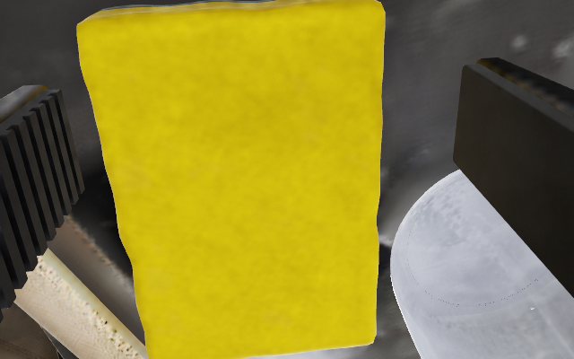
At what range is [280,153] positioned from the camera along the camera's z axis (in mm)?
132

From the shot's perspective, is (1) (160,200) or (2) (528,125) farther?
(1) (160,200)

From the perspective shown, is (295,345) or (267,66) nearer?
(267,66)

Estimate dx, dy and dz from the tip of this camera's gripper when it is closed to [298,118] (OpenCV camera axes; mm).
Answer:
(7, 0, 17)

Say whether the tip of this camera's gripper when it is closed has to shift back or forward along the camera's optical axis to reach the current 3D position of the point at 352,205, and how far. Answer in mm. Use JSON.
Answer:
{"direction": "forward", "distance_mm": 29}

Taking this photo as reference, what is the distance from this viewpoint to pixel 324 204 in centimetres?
14.0

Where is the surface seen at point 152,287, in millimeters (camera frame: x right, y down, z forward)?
(-38, 31, 147)

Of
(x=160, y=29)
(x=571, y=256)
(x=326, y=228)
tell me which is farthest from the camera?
(x=326, y=228)

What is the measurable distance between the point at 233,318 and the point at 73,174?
0.245 ft

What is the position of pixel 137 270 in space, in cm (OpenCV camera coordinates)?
(-4.2, 2.6, 14.5)

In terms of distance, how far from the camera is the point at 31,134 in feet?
0.265

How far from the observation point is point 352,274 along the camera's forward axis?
15.0 centimetres

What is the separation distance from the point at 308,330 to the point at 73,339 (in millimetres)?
73

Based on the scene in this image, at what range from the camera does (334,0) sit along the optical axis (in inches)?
4.71

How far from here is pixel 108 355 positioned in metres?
0.165

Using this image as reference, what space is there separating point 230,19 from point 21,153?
0.058 meters

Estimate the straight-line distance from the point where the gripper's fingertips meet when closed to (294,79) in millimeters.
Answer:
17

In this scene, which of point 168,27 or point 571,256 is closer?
point 571,256

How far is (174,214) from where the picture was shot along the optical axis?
0.137 meters

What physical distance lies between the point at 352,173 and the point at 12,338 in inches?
11.01

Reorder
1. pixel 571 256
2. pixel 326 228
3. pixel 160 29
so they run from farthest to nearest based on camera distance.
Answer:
pixel 326 228
pixel 160 29
pixel 571 256

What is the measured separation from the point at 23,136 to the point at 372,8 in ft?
0.260

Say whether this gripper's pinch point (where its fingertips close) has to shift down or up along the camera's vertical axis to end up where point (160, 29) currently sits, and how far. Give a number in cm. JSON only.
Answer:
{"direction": "up", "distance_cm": 1.8}

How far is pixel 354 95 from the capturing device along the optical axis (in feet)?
0.416

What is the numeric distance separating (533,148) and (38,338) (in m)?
0.327

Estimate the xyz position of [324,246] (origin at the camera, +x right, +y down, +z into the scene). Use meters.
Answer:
(0.011, 0.019, 0.146)

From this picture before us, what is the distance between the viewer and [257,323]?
6.14 inches
